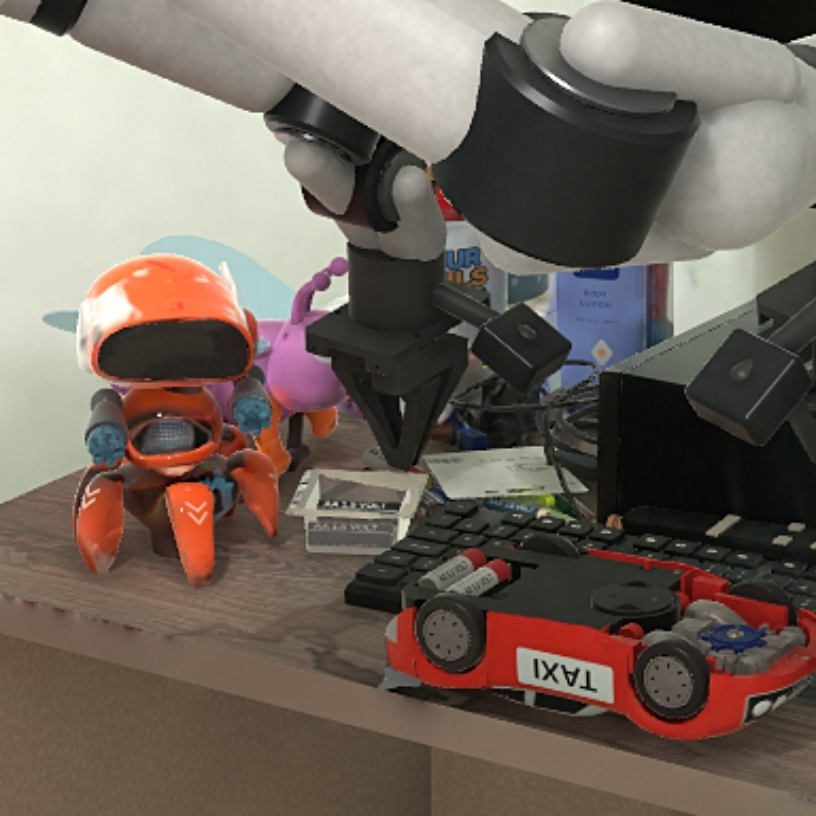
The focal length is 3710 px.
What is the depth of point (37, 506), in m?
2.228
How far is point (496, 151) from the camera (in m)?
1.378
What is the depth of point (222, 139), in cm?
253.5
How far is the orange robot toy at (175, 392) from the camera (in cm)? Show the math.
Physical size: about 17.7 cm
Endpoints: (175, 255), (175, 558)
Size in the image = 558 - 255 = 303 px
Distance = focal length * physical size / size in the image = 3710 * 17.7 / 303 = 216.7 cm
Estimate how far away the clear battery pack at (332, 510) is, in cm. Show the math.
Physical size: about 7.3 cm
Endpoints: (286, 509), (413, 513)
Size in the image = sqrt((413 - 286)^2 + (513 - 509)^2) = 127 px
Distance = focal length * physical size / size in the image = 3710 * 7.3 / 127 = 213.3 cm
